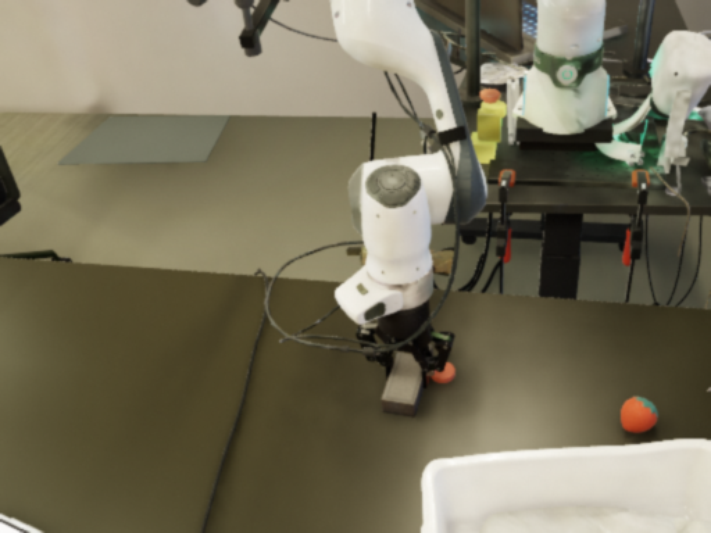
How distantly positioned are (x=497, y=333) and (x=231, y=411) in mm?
434

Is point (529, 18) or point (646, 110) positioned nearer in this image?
point (646, 110)

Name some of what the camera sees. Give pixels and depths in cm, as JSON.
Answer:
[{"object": "red toy strawberry", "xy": [639, 411], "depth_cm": 105.3}, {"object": "grey block", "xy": [407, 394], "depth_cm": 113.2}, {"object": "white rounded equipment", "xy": [674, 97], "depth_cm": 126.2}]

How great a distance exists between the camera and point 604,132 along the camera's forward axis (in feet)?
4.595

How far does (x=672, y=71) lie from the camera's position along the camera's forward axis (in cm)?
124.8

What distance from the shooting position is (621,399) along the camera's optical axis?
112.6 cm

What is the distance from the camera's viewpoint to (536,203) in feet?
4.437

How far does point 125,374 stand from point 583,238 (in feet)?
5.314

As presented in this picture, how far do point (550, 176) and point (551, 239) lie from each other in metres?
0.145

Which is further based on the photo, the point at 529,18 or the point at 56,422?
the point at 529,18

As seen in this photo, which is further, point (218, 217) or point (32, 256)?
point (218, 217)

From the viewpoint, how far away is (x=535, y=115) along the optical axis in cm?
142.8

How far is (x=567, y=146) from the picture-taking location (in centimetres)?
144.6

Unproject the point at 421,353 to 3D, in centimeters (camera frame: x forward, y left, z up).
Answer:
(111.8, -9.4, -12.3)

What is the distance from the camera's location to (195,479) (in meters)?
1.087

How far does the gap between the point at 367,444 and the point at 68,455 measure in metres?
0.435

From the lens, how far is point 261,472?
42.74 inches

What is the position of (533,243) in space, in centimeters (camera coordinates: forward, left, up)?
(261.4, -59.2, 7.6)
